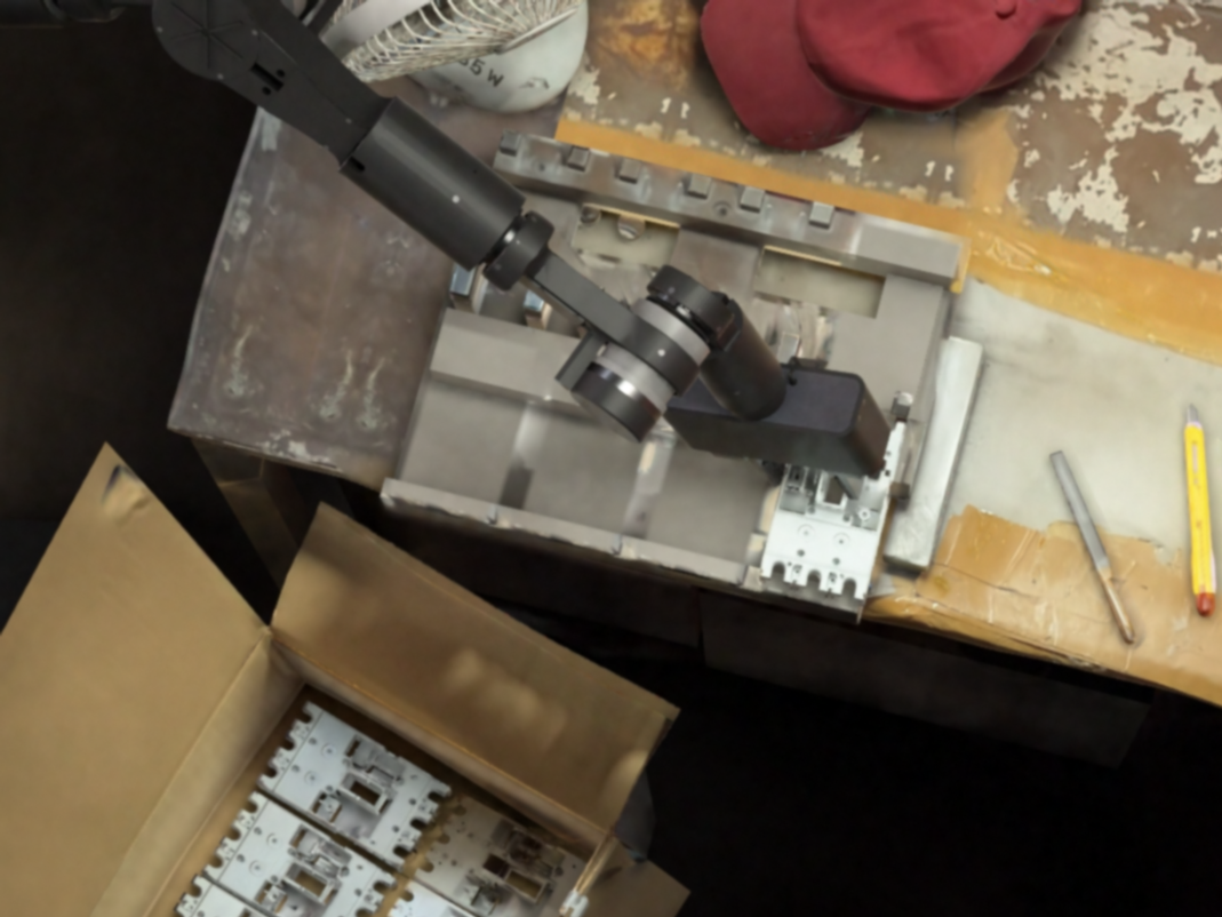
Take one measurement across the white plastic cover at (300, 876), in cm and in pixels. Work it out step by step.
Physical span ≈ 10.9 cm
Opposite edges: (237, 838), (356, 911)
Span in the image = sqrt((356 - 237)^2 + (911 - 838)^2) = 140 px
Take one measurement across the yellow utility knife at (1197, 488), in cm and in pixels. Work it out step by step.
Physical span ≈ 15.8 cm
Opposite edges: (1191, 402), (1206, 617)
Span in the image = sqrt((1206 - 1191)^2 + (617 - 402)^2) = 216 px
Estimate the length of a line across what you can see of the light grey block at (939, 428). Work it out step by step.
Physical span ≈ 17.2 cm
Opposite edges: (904, 566), (963, 339)
Span in the image = sqrt((963 - 904)^2 + (566 - 339)^2) = 235 px
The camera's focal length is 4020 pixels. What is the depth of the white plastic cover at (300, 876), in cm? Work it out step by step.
Depth = focal length * physical span / span in the image = 4020 * 10.9 / 140 = 313.0 cm
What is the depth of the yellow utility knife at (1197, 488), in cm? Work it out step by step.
Depth = focal length * physical span / span in the image = 4020 * 15.8 / 216 = 294.1 cm
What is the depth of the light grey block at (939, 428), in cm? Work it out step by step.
Depth = focal length * physical span / span in the image = 4020 * 17.2 / 235 = 294.2 cm
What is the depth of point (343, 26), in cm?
267.7
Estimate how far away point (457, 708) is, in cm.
295.5
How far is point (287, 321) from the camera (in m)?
2.92
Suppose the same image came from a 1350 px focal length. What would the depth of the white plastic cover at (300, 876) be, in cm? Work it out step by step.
Depth = focal length * physical span / span in the image = 1350 * 10.9 / 140 = 105.1 cm
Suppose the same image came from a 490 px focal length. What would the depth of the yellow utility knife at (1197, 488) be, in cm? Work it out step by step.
Depth = focal length * physical span / span in the image = 490 * 15.8 / 216 = 35.8 cm
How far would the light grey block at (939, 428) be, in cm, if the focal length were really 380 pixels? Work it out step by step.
Depth = focal length * physical span / span in the image = 380 * 17.2 / 235 = 27.8 cm
